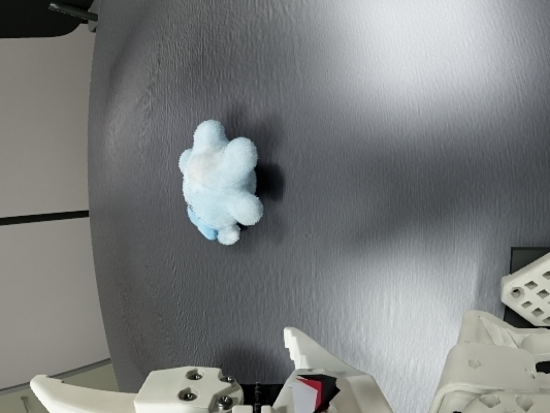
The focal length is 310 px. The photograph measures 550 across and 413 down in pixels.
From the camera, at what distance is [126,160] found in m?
0.393

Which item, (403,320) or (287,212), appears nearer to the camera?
(403,320)

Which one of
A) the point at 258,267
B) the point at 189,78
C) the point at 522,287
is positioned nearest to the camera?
the point at 522,287

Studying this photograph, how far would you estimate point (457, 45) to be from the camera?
0.146m

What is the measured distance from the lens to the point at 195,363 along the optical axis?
325 millimetres

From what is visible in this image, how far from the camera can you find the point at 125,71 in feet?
1.288

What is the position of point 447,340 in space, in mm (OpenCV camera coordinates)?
(110, 83, 161)

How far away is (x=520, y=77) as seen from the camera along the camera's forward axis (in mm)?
126

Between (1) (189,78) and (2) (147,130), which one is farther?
(2) (147,130)

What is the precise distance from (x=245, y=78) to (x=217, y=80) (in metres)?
0.037

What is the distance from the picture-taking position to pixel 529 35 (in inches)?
4.59

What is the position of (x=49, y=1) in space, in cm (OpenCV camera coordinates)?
(-90.0, -84.7, 81.5)

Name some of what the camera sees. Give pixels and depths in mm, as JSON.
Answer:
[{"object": "light blue doll", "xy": [223, 192], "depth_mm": 207}]

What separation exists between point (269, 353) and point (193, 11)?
1.184ft

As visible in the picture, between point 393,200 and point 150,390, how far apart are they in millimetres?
165

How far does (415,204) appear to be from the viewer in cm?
17.4

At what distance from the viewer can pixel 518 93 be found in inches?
5.04

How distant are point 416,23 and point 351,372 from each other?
19.8 centimetres
